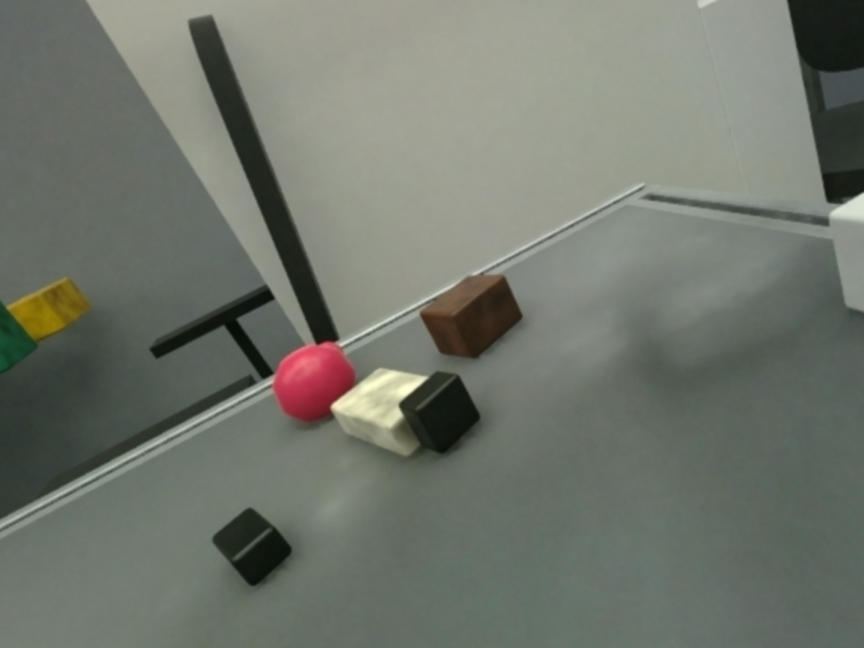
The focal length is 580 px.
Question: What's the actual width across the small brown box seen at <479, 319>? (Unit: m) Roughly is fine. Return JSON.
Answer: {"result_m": 0.06}

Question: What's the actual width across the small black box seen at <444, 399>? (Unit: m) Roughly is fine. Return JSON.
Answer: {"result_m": 0.03}

